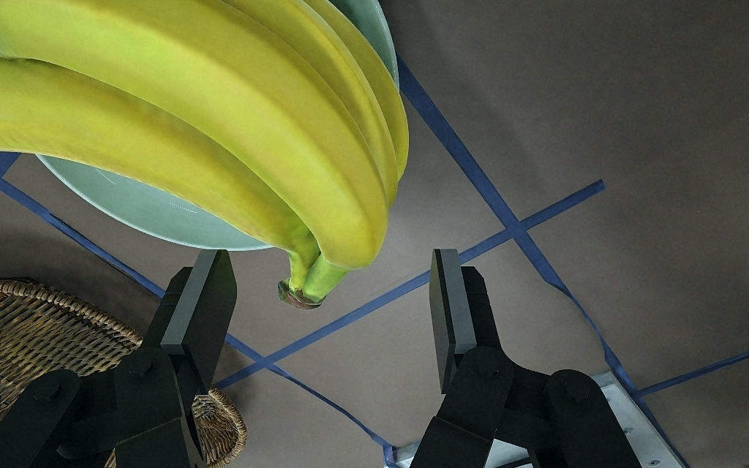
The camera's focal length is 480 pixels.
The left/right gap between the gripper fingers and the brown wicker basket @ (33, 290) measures 20.5 cm left.
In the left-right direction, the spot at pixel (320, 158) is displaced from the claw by 0.4 cm left.
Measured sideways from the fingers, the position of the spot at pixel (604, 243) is 17.2 cm right.
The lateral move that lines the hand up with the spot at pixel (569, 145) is 12.9 cm right.
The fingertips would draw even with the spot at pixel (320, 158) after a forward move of 2.4 cm.
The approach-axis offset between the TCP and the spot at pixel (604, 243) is 14.4 cm.
